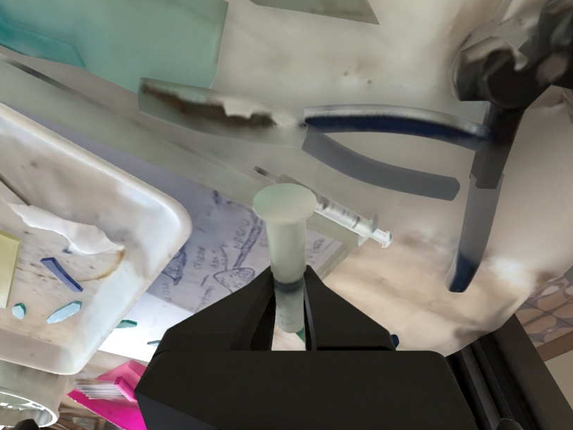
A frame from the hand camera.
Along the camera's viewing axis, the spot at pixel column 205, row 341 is 7.5 centimetres out.
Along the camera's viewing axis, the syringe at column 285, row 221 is 10.5 centimetres out.
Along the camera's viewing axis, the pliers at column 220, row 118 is 14.4 centimetres out.
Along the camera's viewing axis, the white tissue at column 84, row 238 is 20.4 centimetres out.
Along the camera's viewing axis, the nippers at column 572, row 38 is 11.6 centimetres out.
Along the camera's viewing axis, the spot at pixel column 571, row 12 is 11.1 centimetres out.
